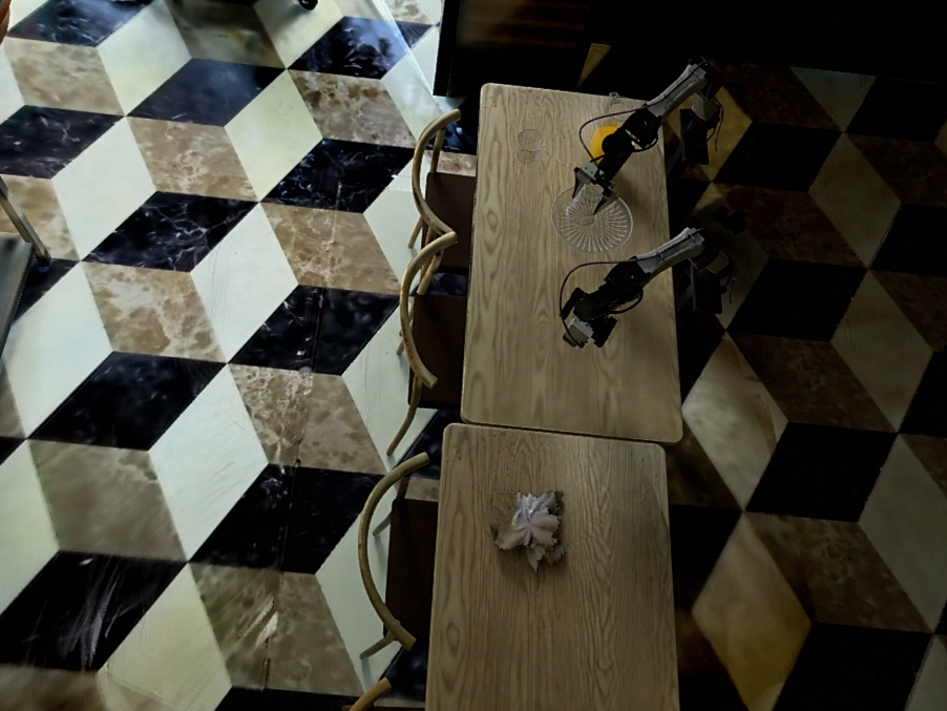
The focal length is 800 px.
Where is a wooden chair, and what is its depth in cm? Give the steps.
Pixel: (407, 565)
Edge pixels: (390, 643), (402, 463)
Apparent size = √((402 − 390)² + (643 − 463)²) = 180 px
Real size ≈ 47.0 cm
Distance from the camera = focal length × real size ÷ apparent size = 800 × 47.0 ÷ 180 = 208.9 cm
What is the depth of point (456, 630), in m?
1.896
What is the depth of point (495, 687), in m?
1.849
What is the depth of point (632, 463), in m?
2.100
